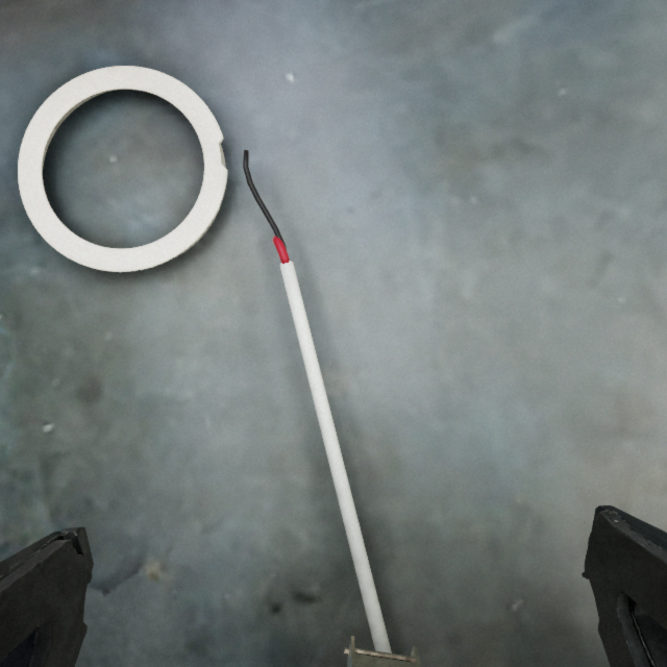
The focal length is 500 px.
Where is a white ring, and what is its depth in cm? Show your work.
Location: (35, 154)
Endpoints: (17, 168), (227, 168)
Size in pixels = 227 - 17 = 210 px
Actual size ≈ 8.5 cm
Depth = focal length * actual size / size in pixels = 500 * 8.5 / 210 = 20.2 cm
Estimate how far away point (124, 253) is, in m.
0.201
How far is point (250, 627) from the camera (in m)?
0.204
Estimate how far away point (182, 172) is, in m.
0.213
